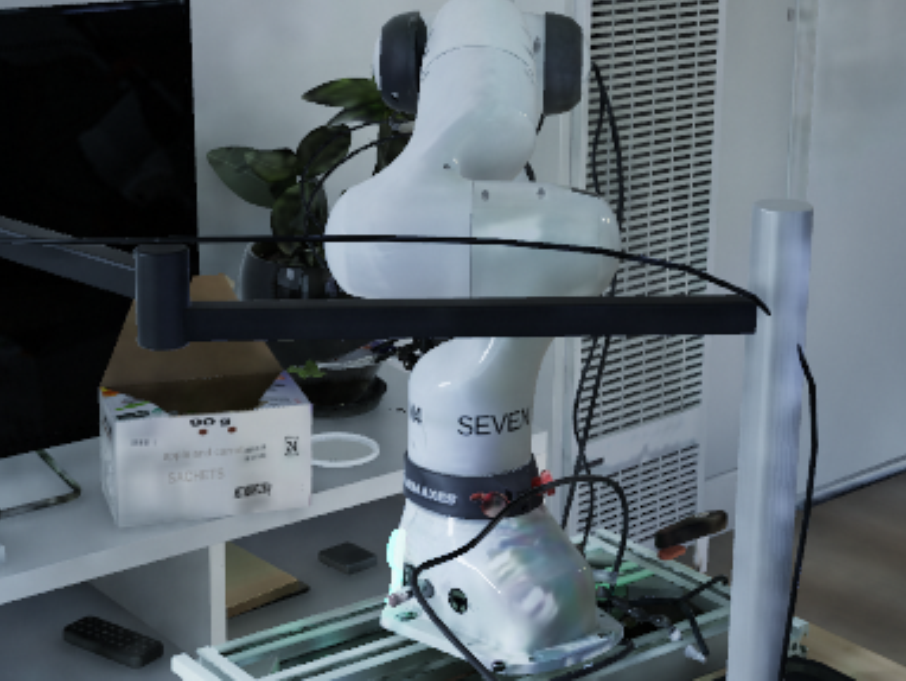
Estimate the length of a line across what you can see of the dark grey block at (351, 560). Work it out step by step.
Actual span ≈ 7.0 cm
Opposite edges: (327, 548), (369, 569)
Span in pixels = sqrt((369 - 327)^2 + (569 - 548)^2) = 47 px
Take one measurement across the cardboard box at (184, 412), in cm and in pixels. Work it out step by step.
Actual span ≈ 26.3 cm
Opposite edges: (99, 412), (310, 412)
Span in pixels = 310 - 99 = 211 px
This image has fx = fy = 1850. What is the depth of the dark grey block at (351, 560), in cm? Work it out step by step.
Distance = focal length * actual span / span in pixels = 1850 * 7.0 / 47 = 275.5 cm
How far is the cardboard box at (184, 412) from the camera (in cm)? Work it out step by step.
Distance = focal length * actual span / span in pixels = 1850 * 26.3 / 211 = 230.6 cm
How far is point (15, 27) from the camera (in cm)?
230.3
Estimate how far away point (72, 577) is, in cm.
218.0
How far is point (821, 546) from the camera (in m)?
3.684
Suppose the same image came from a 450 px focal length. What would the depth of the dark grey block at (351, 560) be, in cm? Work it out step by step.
Distance = focal length * actual span / span in pixels = 450 * 7.0 / 47 = 67.0 cm
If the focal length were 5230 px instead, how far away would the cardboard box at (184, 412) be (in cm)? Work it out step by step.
Distance = focal length * actual span / span in pixels = 5230 * 26.3 / 211 = 651.9 cm
